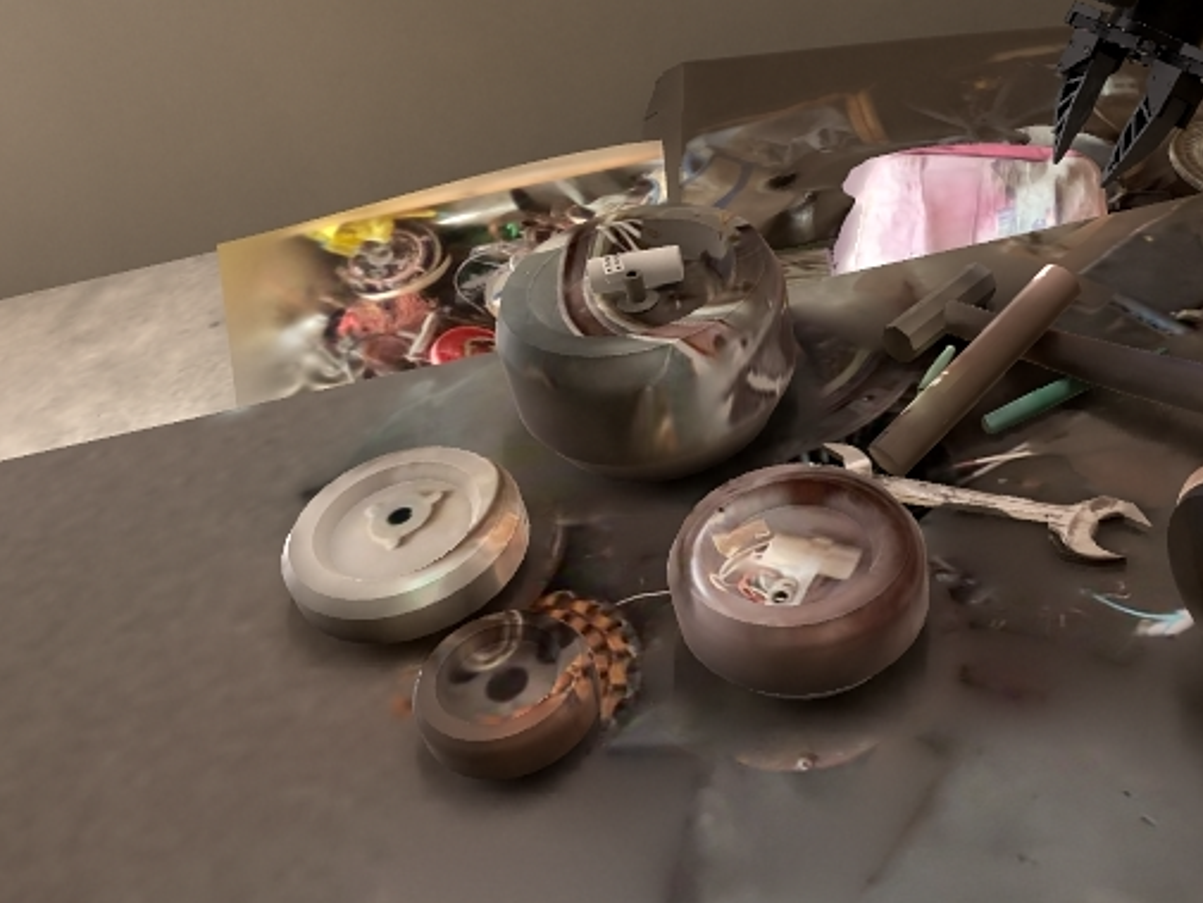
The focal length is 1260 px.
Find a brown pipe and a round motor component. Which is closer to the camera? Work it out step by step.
Brown pipe: pixel (896, 458), depth ≈ 88.4 cm
Round motor component: pixel (463, 706), depth ≈ 77.2 cm
Comparison: 77.2 < 88.4
Answer: round motor component
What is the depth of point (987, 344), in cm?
90.5
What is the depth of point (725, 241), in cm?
94.3
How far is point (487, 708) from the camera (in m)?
0.767
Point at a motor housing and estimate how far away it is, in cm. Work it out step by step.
Pixel: (696, 299)
Opposite edges: (509, 390), (787, 297)
Apparent size = √((787 - 509)² + (390 - 297)²) = 293 px
Physical size ≈ 21.4 cm
Distance = focal length · physical size / apparent size = 1260 · 21.4 / 293 = 92.0 cm
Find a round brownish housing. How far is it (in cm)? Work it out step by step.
Pixel: (763, 587)
Opposite edges: (669, 591), (926, 571)
Apparent size = √((926 - 669)² + (591 - 571)²) = 258 px
Physical size ≈ 15.5 cm
Distance = focal length · physical size / apparent size = 1260 · 15.5 / 258 = 75.7 cm
